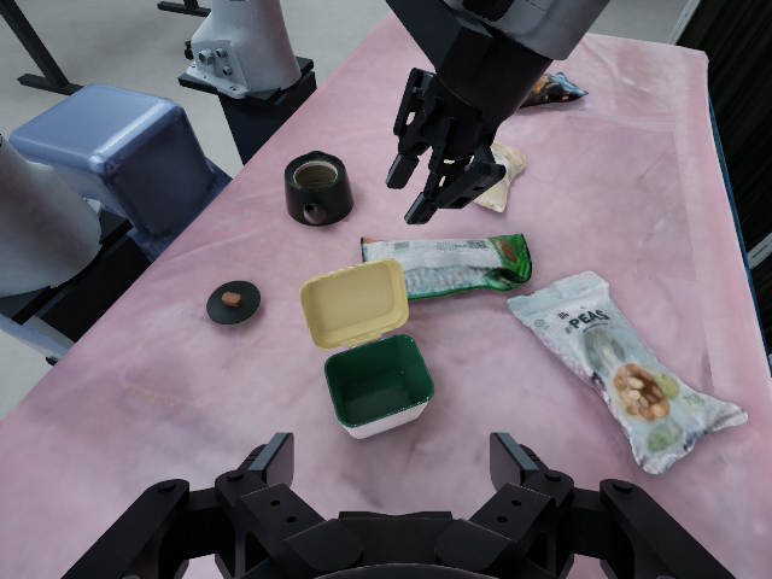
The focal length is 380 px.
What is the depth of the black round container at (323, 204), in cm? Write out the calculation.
True span: about 10.3 cm
Edge pixels: (308, 153), (326, 225)
Apparent span = sqrt((326 - 308)^2 + (225 - 153)^2) = 74 px
Distance from the camera = focal length * true span / apparent span = 380 * 10.3 / 74 = 52.9 cm
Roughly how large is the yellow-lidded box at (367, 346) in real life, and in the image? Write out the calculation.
True span: about 14.5 cm
Edge pixels: (346, 268), (390, 428)
Apparent span = sqrt((390 - 346)^2 + (428 - 268)^2) = 166 px
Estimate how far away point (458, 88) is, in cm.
26.5
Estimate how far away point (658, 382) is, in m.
0.36
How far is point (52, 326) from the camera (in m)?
0.45
